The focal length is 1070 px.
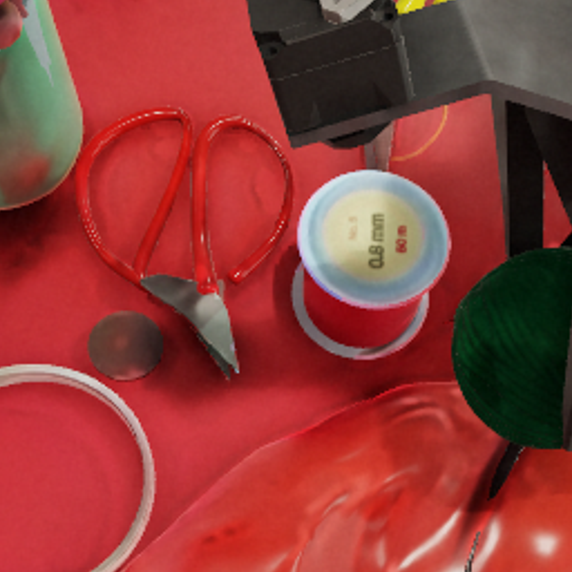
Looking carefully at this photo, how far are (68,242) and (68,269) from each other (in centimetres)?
1.1

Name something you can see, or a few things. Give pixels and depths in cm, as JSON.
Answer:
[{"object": "white ring", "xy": [16, 372], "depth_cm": 37.7}, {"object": "small red scissors", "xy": [191, 302], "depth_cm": 39.3}]

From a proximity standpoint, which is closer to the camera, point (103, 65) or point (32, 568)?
point (32, 568)

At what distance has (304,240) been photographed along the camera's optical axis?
36.2 centimetres

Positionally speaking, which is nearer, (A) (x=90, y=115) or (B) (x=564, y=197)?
(B) (x=564, y=197)

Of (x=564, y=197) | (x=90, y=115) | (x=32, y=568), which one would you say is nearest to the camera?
(x=564, y=197)

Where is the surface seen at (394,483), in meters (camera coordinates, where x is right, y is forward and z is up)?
(0.037, 0.355, -0.067)

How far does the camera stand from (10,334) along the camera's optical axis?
0.39 metres

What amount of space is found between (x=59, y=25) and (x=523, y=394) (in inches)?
10.54

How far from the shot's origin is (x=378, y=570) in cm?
35.3

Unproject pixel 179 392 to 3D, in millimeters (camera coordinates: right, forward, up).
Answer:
(-38, 386, -38)

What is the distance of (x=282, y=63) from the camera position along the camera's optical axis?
0.640ft

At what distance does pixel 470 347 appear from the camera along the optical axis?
285 mm

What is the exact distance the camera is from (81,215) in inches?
16.14

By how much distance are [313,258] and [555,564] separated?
133mm

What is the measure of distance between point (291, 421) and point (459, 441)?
0.06 meters

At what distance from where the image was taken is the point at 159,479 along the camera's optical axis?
0.37 metres

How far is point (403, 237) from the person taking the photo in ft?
1.19
